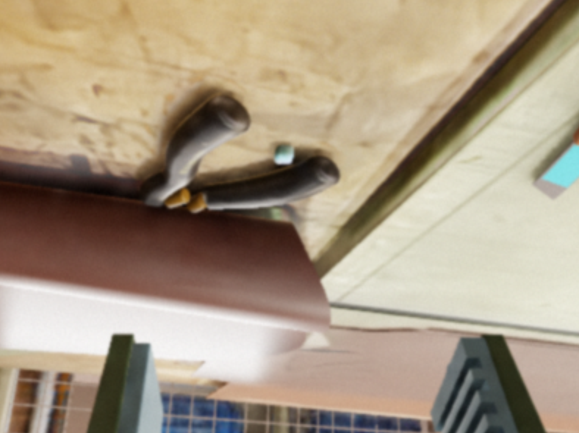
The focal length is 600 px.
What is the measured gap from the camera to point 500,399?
9.3cm

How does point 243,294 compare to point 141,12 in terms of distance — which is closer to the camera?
point 141,12

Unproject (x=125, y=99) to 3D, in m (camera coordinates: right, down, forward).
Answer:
(-0.090, -0.065, 0.327)

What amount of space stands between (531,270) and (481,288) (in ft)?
0.170

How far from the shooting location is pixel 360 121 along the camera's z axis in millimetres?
344

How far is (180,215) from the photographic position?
399mm

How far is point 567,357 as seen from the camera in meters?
0.730

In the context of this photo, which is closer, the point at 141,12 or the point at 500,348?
the point at 500,348

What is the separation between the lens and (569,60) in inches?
10.43

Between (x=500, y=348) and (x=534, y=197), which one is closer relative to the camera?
(x=500, y=348)

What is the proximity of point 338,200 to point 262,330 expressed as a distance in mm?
273

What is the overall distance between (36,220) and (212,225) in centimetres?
11.2

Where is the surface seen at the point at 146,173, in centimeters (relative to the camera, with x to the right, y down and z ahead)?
(-9.7, -2.9, 40.0)

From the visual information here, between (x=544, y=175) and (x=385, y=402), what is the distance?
0.853 meters

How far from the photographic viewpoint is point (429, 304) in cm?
57.2

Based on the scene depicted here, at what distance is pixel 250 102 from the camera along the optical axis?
32.9 cm

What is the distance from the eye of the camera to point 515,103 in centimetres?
29.2
